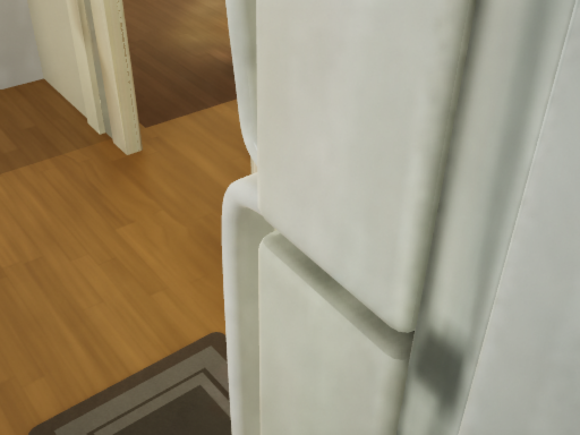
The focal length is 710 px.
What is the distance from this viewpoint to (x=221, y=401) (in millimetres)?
1629

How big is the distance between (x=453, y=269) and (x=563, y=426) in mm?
42

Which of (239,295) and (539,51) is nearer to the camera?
(539,51)

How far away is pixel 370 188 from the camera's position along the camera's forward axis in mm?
175

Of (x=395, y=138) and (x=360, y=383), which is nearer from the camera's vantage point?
(x=395, y=138)

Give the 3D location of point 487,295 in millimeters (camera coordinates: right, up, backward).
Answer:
(45, -18, -162)

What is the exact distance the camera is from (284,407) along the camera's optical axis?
268 mm

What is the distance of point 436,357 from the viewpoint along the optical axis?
18.6 cm

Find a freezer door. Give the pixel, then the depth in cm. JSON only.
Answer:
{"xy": [327, 116], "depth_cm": 17.9}

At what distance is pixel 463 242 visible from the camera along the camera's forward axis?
0.531 feet

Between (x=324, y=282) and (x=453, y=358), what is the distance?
5.4 cm

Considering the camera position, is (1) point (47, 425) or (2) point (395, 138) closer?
(2) point (395, 138)

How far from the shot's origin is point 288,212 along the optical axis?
213 millimetres

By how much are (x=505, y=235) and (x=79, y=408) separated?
63.52 inches

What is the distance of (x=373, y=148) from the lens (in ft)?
0.555

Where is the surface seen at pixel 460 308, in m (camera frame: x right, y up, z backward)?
(0.041, -0.022, -0.171)

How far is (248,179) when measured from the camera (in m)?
0.267

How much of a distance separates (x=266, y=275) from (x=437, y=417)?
75mm
